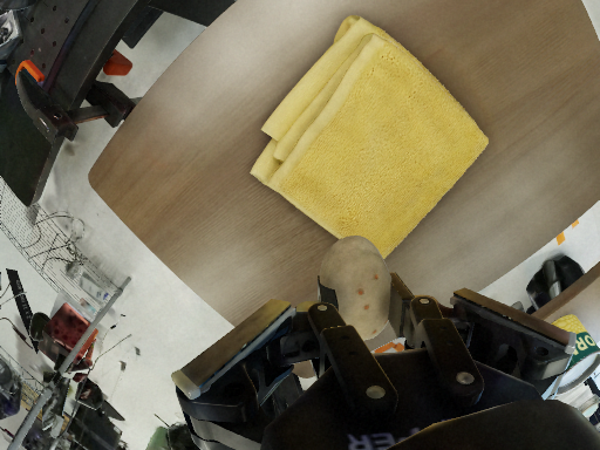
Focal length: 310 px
<question>I need the actual distance from the beige potato at pixel column 367, row 309 to the yellow towel at pixel column 396, row 154, not the on-screen one. Give it in inches.</question>
<answer>Around 6.9in.</answer>
<question>Report the depth value at the yellow towel at pixel column 396, row 154. Give it in inches.</question>
<answer>Around 10.7in.</answer>
<question>Please compare pixel column 394, row 383 and pixel column 285, row 196 and say which is nearer to the camera.</question>
<answer>Pixel column 394, row 383.</answer>
<question>When you look at this picture and think about how far things are from the camera, which would you say is nearer, pixel column 168, row 363 or the beige potato at pixel column 367, row 309?</question>
<answer>The beige potato at pixel column 367, row 309.</answer>
